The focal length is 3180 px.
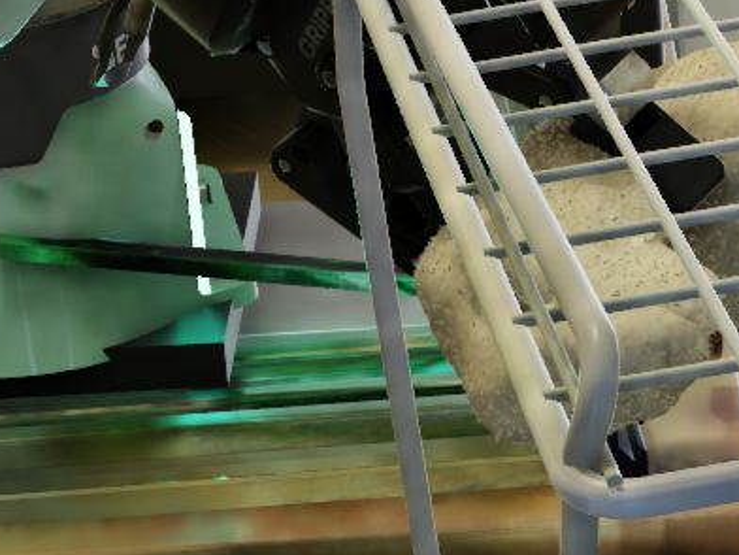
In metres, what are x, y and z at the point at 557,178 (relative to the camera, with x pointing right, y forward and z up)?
(0.033, 0.567, 0.018)

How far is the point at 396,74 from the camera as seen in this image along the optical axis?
2.029 ft

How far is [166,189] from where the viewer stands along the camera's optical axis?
1294mm

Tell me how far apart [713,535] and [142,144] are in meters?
0.277

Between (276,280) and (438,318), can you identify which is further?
(276,280)

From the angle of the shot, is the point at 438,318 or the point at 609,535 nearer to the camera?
the point at 438,318

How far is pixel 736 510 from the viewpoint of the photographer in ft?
4.078

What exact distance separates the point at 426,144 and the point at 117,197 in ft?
2.301

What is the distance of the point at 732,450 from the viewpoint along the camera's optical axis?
1292mm

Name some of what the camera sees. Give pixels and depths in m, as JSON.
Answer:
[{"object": "wire shelf", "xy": [581, 470], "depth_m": 0.472}]

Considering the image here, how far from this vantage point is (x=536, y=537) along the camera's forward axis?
1246mm

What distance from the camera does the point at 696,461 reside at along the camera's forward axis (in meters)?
1.285

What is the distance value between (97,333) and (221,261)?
58 millimetres

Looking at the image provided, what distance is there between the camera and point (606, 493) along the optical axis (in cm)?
46.7

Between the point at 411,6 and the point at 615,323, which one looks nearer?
the point at 411,6

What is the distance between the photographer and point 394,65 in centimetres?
62.2

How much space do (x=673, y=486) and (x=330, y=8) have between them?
39.1 cm

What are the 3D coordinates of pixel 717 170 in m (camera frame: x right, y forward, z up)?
(0.089, 0.810, 0.027)
